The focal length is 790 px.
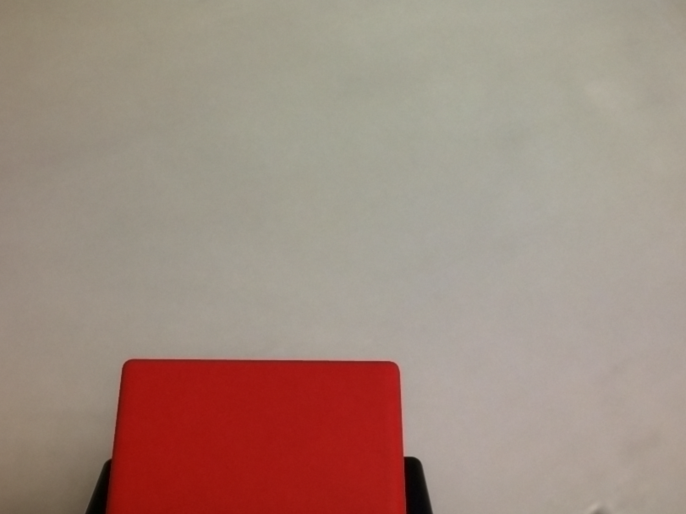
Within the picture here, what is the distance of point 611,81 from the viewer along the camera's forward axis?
304 millimetres

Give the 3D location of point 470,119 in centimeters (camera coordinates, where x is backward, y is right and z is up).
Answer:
(-29.5, 4.7, 5.1)

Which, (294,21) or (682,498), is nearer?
(682,498)

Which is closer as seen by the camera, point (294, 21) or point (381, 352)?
point (381, 352)

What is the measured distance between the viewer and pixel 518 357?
257 mm

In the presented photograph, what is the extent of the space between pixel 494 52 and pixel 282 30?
83mm

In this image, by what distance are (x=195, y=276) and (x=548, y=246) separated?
12.1 centimetres

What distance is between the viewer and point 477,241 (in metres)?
0.274

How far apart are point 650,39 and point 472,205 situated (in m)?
0.106

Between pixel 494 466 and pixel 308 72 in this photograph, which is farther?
pixel 308 72

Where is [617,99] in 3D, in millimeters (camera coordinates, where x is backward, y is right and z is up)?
(-301, 103, 59)

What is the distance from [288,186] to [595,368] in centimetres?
12.0

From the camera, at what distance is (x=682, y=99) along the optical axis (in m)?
0.302

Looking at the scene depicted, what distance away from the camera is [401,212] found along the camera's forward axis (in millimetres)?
278

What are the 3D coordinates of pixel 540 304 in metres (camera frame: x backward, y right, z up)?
(-0.265, 0.066, -0.016)

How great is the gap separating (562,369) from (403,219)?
0.073m

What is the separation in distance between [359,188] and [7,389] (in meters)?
0.136

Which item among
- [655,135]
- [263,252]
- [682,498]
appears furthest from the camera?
[655,135]

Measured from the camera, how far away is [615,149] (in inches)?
11.47

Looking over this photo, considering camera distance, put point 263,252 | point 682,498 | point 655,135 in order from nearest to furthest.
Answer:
1. point 682,498
2. point 263,252
3. point 655,135

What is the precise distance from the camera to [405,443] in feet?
0.801

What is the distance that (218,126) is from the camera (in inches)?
11.43

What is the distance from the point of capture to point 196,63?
11.90 inches
